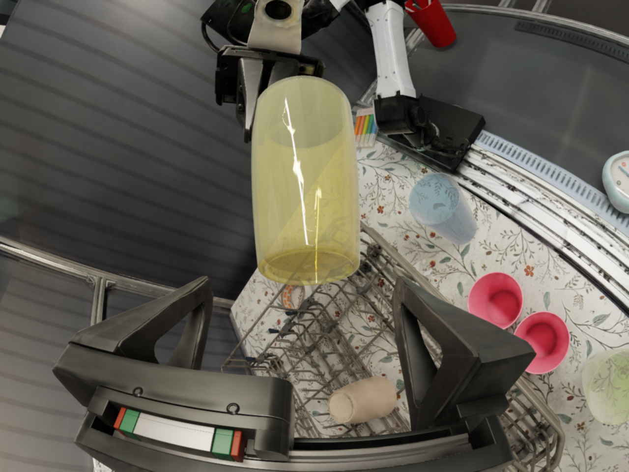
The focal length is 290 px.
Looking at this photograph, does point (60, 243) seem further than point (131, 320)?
Yes

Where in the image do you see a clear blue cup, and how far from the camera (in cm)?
[440,204], 46.7 cm

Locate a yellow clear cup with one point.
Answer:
(290, 162)

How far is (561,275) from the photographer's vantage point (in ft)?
1.079

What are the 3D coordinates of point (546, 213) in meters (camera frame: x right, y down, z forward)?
(0.387, -0.038, 0.370)

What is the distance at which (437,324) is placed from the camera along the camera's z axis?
0.285 ft

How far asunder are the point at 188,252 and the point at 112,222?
24.6cm

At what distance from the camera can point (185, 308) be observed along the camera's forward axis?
0.356 feet

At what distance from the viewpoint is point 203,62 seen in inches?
20.98

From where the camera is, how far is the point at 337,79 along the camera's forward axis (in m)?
0.713

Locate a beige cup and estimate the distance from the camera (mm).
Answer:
(366,407), 371 mm

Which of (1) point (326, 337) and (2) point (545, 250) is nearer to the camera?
(2) point (545, 250)

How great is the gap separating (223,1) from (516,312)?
572 mm

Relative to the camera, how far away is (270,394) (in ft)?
0.181

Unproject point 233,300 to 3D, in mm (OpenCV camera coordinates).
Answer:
(-296, 236, 1007)

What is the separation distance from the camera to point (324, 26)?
0.302 m

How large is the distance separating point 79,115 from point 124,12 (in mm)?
245

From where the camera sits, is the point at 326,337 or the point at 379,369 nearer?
the point at 379,369

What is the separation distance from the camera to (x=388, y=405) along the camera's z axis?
40.3 centimetres

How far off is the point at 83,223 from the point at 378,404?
787mm

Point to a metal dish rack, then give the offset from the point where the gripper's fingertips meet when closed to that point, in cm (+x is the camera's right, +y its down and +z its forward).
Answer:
(421, 281), offset (14.4, 3.2, 21.0)
